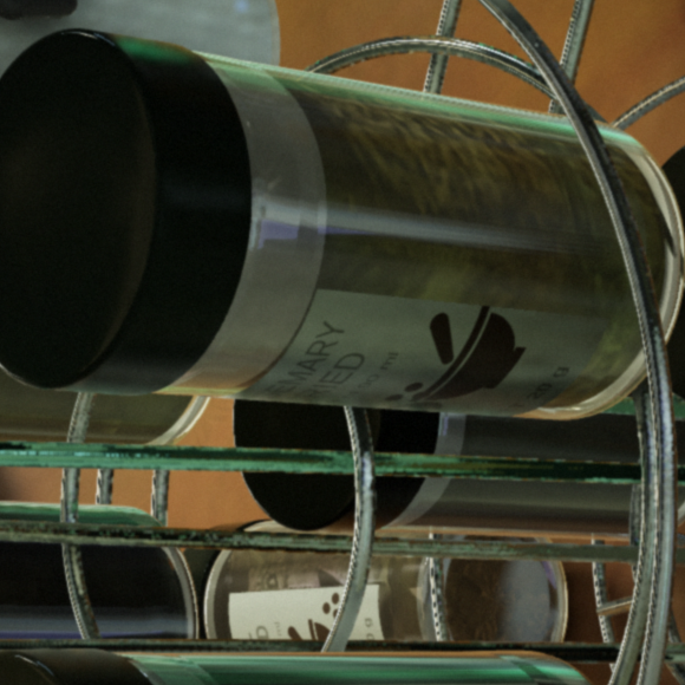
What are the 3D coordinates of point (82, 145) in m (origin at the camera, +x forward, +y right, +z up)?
(0.313, -0.031, 0.023)

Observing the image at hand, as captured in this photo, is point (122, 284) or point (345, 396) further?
point (345, 396)

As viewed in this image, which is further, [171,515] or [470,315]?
[171,515]

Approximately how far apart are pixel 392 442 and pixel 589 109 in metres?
0.106

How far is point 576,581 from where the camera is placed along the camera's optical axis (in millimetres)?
576

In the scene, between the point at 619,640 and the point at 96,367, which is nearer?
the point at 96,367

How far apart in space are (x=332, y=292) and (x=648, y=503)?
0.224 ft

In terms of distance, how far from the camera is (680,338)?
412 mm

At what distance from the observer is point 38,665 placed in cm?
31.3

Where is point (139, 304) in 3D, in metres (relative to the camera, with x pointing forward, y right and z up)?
(0.303, -0.023, 0.004)

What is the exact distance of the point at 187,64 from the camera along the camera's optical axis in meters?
0.314

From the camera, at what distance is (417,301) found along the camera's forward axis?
32.9 cm

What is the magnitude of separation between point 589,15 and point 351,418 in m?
0.071

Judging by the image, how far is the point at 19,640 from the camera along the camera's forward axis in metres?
0.337

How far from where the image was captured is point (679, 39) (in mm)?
564

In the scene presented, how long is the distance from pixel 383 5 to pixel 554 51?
0.203 feet

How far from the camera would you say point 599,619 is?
546mm
